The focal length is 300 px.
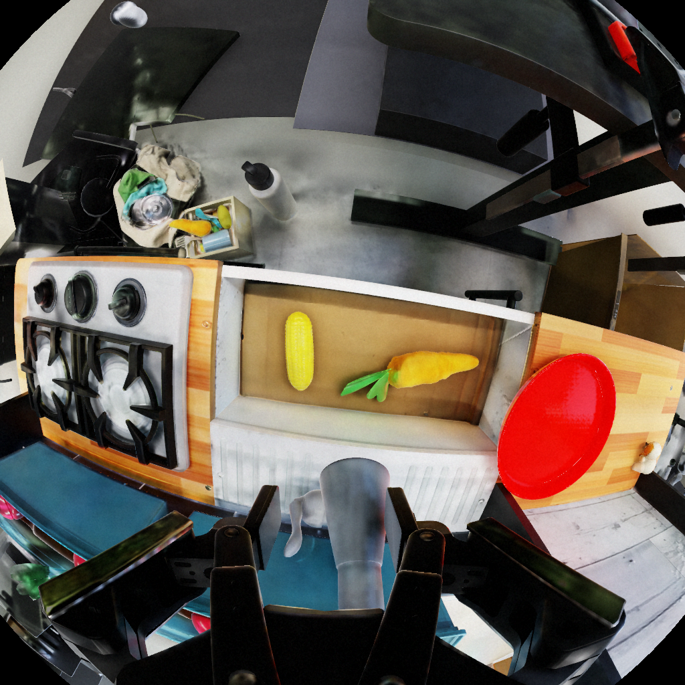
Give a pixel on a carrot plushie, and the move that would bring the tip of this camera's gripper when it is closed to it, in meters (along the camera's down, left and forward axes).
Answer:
(441, 363), offset (-0.050, -0.118, 0.206)

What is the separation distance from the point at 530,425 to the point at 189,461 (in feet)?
1.254

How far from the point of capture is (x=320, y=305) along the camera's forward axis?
35.0 cm

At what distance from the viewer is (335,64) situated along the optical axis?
0.677 m

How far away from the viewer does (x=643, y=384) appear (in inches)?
10.80

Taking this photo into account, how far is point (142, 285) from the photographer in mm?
248

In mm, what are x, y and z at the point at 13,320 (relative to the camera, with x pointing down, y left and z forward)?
(-50, 759, 392)

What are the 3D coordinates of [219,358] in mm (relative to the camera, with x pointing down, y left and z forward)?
(16, 128, 296)

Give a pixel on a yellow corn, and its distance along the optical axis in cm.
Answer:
(294, 342), 32.9 cm

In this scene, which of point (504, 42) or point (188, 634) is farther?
point (188, 634)

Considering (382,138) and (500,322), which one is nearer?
(500,322)

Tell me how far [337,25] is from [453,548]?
4.304 ft

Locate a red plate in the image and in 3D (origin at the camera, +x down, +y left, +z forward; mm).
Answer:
[572, 397], at (64, -265, 273)

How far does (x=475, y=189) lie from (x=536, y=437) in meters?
0.759

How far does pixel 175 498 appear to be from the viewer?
0.296 m

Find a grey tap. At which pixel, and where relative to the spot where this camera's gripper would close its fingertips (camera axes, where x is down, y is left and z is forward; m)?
(344,481), offset (-0.006, -0.006, 0.009)

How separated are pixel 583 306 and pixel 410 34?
30.08 inches

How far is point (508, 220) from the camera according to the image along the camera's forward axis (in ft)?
1.798

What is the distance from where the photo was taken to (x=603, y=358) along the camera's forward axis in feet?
0.882

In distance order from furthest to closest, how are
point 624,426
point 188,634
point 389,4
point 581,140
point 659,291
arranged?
point 581,140, point 659,291, point 624,426, point 188,634, point 389,4

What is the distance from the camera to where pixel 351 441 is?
0.299 metres

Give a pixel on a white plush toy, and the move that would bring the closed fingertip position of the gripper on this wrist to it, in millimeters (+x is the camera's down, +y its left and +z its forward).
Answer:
(646, 463), offset (116, -482, 144)

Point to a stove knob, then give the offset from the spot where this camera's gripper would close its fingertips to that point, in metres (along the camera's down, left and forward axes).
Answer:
(82,285), offset (-0.135, 0.274, 0.108)
